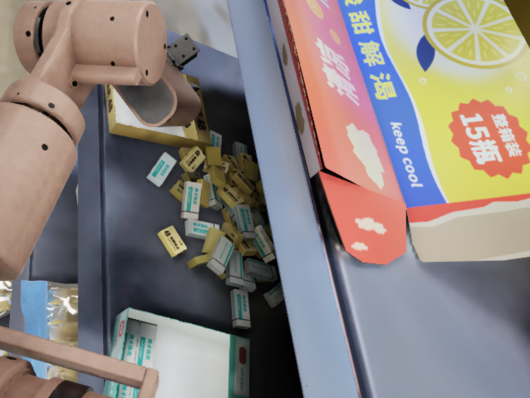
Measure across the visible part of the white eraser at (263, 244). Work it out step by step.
Actual size ≈ 5.0 cm
Endpoints: (254, 228), (272, 259)
Apparent size = √((272 − 254)² + (259 − 228)²) = 36 px
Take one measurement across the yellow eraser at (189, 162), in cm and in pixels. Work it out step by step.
Actual size ≈ 3.9 cm
Endpoints: (183, 170), (200, 150)
Apparent size = √((200 − 183)² + (170 − 150)²) = 26 px
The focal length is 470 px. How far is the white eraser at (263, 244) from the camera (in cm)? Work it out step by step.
Depth = focal length × actual size ÷ apparent size = 470 × 5.0 ÷ 36 = 65.3 cm
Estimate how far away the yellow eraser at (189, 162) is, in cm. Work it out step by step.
Depth = focal length × actual size ÷ apparent size = 470 × 3.9 ÷ 26 = 70.5 cm
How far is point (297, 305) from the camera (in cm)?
26.3
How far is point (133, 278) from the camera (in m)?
0.570
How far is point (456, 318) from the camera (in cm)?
30.8
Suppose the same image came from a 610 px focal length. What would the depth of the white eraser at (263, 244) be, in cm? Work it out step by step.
Depth = focal length × actual size ÷ apparent size = 610 × 5.0 ÷ 36 = 84.7 cm
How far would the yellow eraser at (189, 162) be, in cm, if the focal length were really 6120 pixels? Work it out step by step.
Depth = focal length × actual size ÷ apparent size = 6120 × 3.9 ÷ 26 = 918.0 cm
